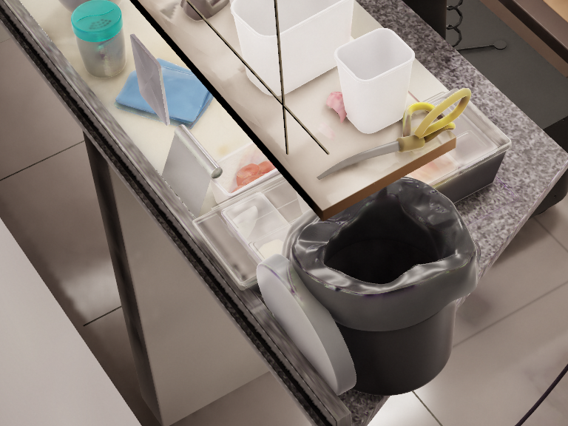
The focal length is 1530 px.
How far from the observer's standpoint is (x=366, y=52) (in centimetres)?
183.2

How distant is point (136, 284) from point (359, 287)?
37.10 inches

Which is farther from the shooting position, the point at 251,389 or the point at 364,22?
the point at 251,389

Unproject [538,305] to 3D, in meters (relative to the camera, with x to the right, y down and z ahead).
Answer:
(0.573, 0.207, 3.442)

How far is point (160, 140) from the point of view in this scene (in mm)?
2557

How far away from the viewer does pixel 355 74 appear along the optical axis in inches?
72.64

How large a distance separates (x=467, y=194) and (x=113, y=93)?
641mm

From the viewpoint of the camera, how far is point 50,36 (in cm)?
274.2

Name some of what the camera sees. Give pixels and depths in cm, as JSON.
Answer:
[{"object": "scissors", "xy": [415, 141], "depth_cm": 179.9}, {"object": "grey bin lid", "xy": [339, 371], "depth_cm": 209.2}, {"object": "shaker jar", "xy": [114, 58], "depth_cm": 263.0}, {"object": "small white pot", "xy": [362, 72], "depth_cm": 185.0}]

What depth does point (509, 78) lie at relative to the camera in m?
3.356

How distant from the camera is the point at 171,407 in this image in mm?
3243

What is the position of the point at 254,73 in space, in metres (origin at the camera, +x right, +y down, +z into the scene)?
(-0.034, -0.164, 1.802)

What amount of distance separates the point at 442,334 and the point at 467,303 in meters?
1.313

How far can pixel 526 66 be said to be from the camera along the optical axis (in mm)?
3377

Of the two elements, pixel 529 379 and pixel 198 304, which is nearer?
pixel 198 304

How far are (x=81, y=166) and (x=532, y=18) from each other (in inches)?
45.64

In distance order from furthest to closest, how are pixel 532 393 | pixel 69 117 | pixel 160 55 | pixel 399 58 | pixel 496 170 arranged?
pixel 69 117, pixel 532 393, pixel 160 55, pixel 496 170, pixel 399 58

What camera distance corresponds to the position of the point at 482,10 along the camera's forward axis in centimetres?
350.4
